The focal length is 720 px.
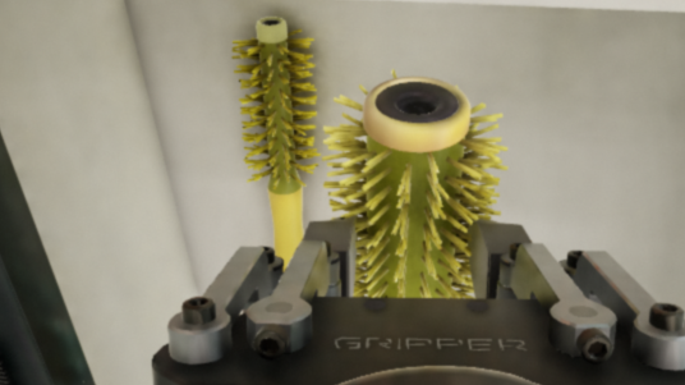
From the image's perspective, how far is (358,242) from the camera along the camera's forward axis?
0.706ft

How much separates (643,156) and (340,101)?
0.551ft

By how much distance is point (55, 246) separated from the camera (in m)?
0.343

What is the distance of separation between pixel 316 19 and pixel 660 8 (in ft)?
0.623

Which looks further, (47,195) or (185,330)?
(47,195)

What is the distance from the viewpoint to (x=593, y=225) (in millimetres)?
341

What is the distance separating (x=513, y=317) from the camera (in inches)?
5.31

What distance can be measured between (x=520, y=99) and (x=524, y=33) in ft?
0.101

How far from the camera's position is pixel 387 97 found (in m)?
0.200

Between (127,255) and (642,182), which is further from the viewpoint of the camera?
(127,255)

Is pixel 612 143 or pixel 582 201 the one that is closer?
pixel 612 143

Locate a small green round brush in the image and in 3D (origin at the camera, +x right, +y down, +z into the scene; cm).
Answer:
[270,44], at (-3.2, -6.6, 32.5)

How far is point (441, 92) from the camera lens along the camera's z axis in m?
0.202

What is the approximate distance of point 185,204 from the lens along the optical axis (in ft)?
1.404

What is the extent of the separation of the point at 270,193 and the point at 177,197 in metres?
0.083

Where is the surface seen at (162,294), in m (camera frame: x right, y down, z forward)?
(-0.104, 0.059, 0.430)

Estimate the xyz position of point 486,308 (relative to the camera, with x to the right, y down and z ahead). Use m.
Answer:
(0.028, 0.022, 0.139)

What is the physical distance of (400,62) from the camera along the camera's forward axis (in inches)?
13.03
